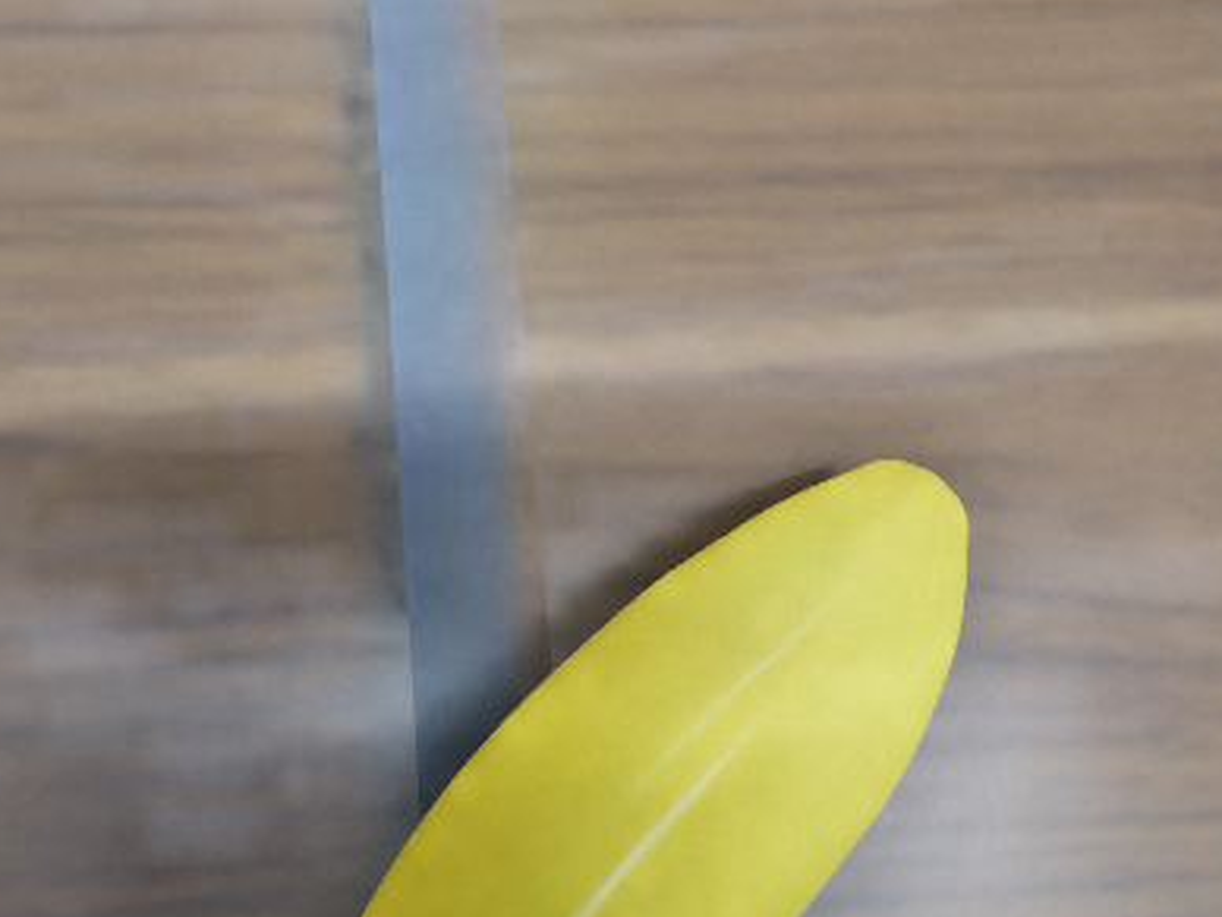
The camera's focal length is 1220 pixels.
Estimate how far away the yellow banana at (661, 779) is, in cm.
12.3
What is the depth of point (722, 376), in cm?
16.5
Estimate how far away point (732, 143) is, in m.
0.17
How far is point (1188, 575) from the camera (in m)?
0.16
